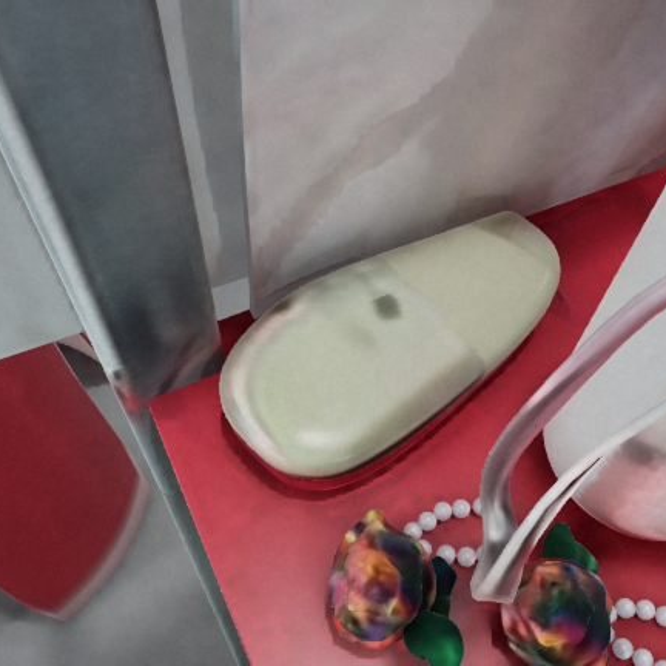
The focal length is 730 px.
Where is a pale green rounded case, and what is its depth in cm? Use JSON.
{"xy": [398, 361], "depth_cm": 27.7}
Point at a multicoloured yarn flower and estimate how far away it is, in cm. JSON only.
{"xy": [389, 588], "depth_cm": 23.3}
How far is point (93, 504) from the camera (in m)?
0.85
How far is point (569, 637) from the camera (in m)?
0.23
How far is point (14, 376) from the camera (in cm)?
68.3
